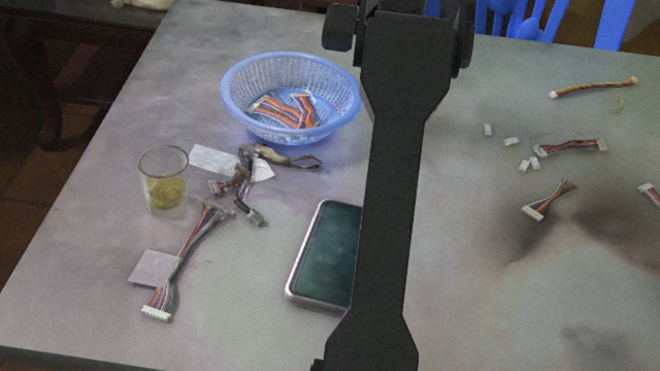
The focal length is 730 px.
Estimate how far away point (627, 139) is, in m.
1.021
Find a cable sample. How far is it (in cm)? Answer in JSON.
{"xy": [270, 152], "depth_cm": 92.1}
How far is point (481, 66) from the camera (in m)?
1.137
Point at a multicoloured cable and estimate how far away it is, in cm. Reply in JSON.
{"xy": [551, 94], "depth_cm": 108.3}
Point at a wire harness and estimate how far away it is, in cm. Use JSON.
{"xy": [284, 117], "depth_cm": 98.7}
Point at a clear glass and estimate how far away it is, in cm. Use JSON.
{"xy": [156, 181], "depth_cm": 79.5}
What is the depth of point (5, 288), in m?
0.748
